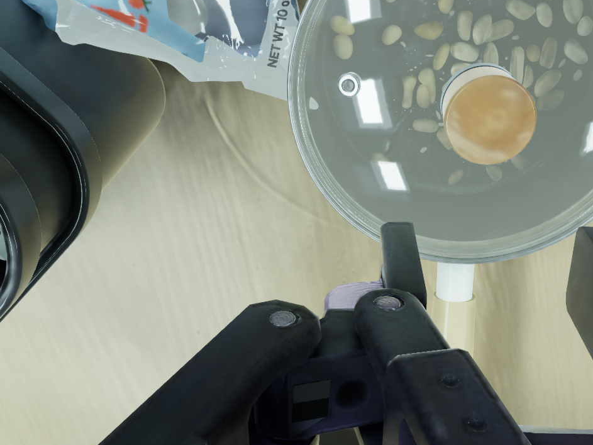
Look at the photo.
| sideways and up-down gripper shift to the spot at pixel (90, 70) | 151 millimeters left, then 11 millimeters up |
| planar fingertip move to the spot at pixel (4, 289) | 141 millimeters left, then 32 millimeters down |
| fingers to the spot at pixel (90, 70) forward along the gripper's pointing direction | 161 millimeters |
